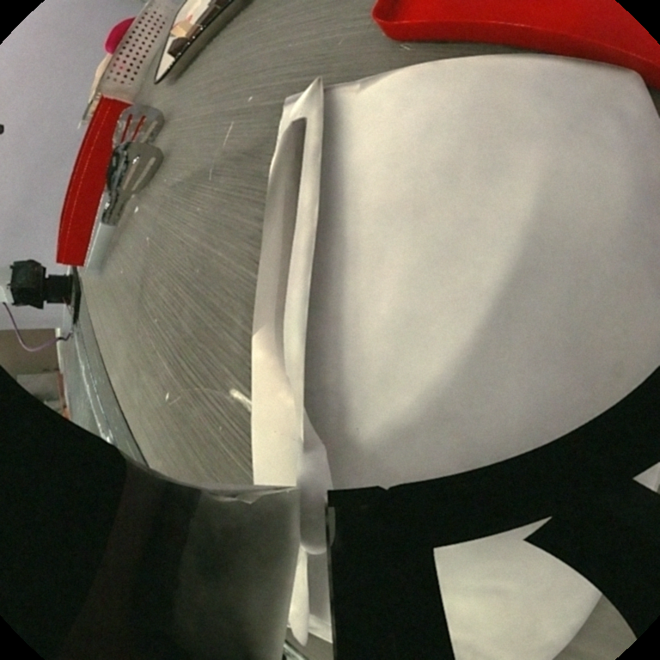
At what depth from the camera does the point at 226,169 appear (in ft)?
0.462

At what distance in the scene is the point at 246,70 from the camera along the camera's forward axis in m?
0.139

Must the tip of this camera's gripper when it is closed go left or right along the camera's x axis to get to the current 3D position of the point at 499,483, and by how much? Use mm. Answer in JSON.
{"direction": "right", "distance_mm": 20}

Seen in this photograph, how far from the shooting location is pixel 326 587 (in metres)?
0.094

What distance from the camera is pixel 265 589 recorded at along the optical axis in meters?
0.029

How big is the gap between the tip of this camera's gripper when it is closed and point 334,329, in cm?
4.5

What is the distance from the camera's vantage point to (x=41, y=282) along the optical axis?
15.76 inches

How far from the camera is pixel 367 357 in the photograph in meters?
0.085

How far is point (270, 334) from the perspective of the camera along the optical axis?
3.70 inches

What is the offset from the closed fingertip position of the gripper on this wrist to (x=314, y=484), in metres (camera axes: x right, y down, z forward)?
(0.000, -0.004, -0.008)

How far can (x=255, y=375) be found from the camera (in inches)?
4.21

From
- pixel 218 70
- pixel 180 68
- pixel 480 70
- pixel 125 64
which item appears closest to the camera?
pixel 480 70

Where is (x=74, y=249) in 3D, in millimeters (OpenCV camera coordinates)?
(-364, -114, 308)

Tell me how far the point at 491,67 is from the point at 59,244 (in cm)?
48.5

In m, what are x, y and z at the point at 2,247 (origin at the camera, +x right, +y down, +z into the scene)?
(-0.905, -0.227, 0.447)

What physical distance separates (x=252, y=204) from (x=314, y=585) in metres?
0.173

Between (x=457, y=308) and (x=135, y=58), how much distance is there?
0.670 m

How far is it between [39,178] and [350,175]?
937 millimetres

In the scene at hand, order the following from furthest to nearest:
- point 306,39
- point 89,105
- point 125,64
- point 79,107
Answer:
point 79,107, point 89,105, point 125,64, point 306,39

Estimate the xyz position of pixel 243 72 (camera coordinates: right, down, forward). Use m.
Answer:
(-0.057, -0.169, 0.140)

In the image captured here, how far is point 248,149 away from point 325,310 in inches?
3.99

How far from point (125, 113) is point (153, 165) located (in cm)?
7.1

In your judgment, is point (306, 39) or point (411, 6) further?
point (306, 39)

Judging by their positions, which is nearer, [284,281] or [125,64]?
[284,281]

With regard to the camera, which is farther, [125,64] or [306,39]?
[125,64]

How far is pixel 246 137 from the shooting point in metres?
0.132

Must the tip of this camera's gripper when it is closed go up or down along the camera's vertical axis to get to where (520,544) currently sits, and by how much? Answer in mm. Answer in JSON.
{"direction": "down", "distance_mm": 17}
